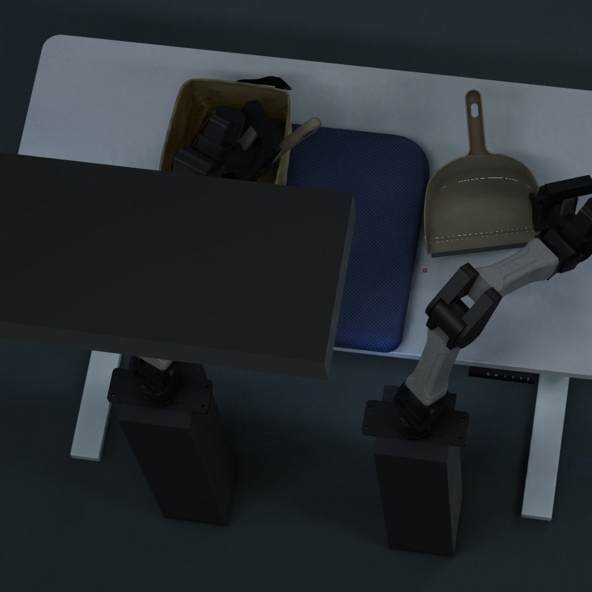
how far the beige brush at <291, 139> from the beige dustpan at <464, 200>
(in meters)
0.4
What is the Euclidean distance between point <394, 388> and point <49, 480>? (in meters)
1.0
Would you say the beige brush at <291, 139> is behind point <49, 480>, depth-wise, from the camera's view? Return a boolean.
False
Not the pixel distance, the real one: how far is point <557, 124> from point <166, 393>? (in meters)
0.9
How far does point <107, 33> sit from point <85, 89>? (in meters)
0.9
